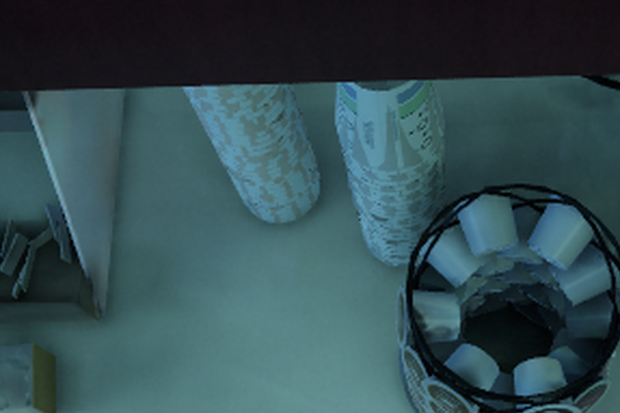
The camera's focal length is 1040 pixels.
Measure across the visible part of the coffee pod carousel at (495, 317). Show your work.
Actual span ≈ 16.1 cm
Edges: (399, 288), (615, 353)
Span in pixels = sqrt((615 - 399)^2 + (353 - 288)^2) = 226 px
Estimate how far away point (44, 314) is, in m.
1.03
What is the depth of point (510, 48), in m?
0.43
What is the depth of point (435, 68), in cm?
44.3
